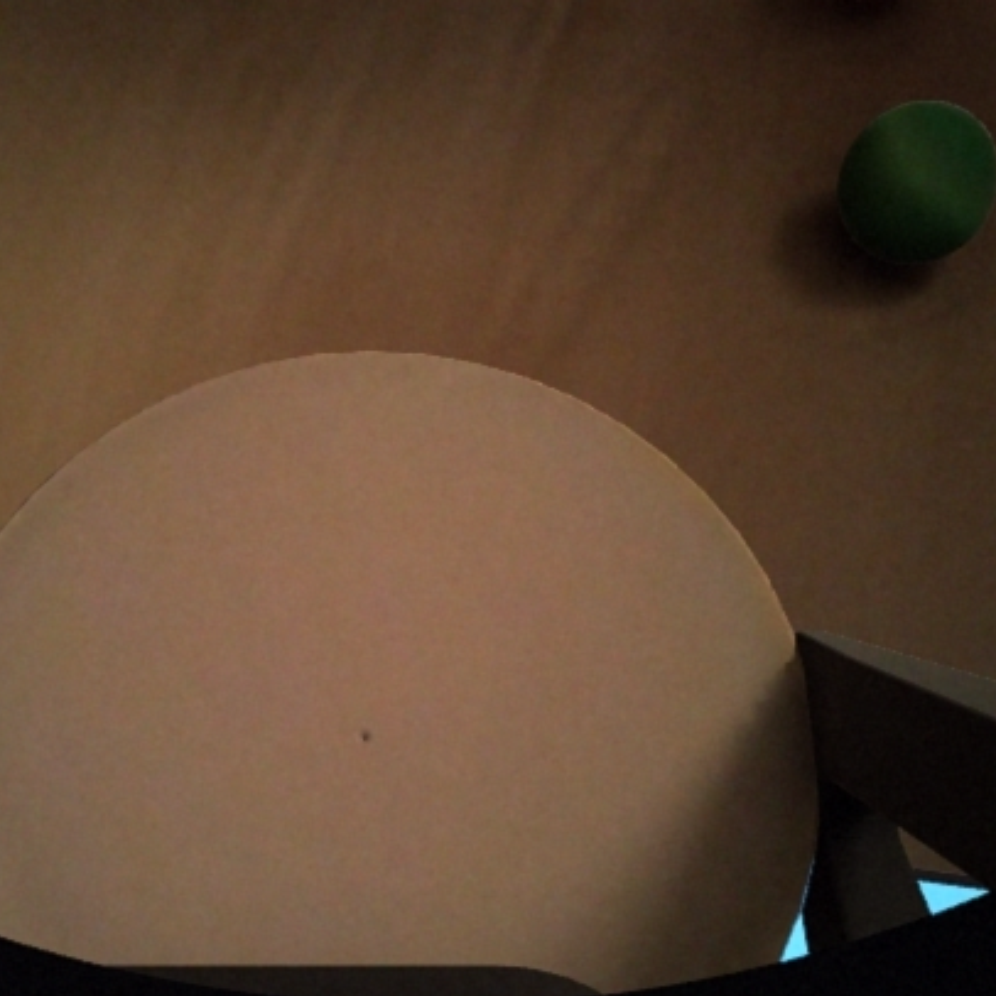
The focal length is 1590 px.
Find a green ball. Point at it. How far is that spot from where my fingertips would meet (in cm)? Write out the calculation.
Where the fingertips would meet: pixel (367, 701), depth ≈ 13.3 cm
Green ball: pixel (938, 170), depth ≈ 27.4 cm
Ahead = object depth - fingertip depth = 27.4 - 13.3 = 14.1 cm
Right of the fingertips ≈ 9.2 cm
Down from the fingertips ≈ -8.2 cm
Distance = √(ahead² + right² + down²) = √(14.1² + 9.2² + (-8.2)²) = 18.7 cm
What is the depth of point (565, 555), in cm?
12.9
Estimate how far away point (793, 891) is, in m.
0.118
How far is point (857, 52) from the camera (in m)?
0.321
